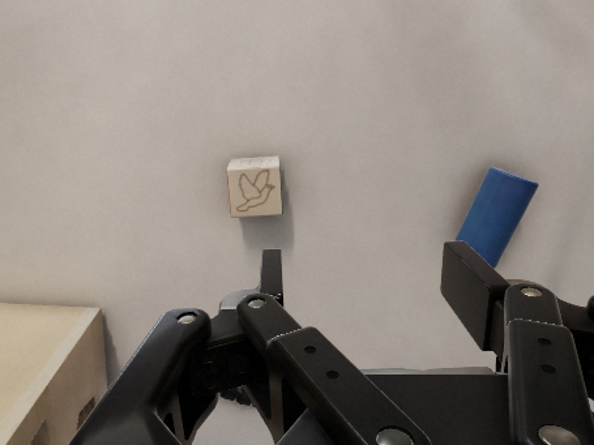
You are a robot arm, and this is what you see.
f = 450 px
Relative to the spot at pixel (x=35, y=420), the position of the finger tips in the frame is higher.
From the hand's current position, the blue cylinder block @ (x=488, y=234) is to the right.
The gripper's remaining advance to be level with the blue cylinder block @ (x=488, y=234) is 96 mm.
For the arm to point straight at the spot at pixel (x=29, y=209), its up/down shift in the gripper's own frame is 19 mm down.
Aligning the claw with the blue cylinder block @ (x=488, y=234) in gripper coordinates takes 96 mm right and 24 mm down.
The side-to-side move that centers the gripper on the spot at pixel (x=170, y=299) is 105 mm left.
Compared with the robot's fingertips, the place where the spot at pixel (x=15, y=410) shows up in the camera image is lower.
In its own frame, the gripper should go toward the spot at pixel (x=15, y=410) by 161 mm left and 91 mm down.
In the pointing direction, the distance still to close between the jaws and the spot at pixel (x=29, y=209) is 121 mm.
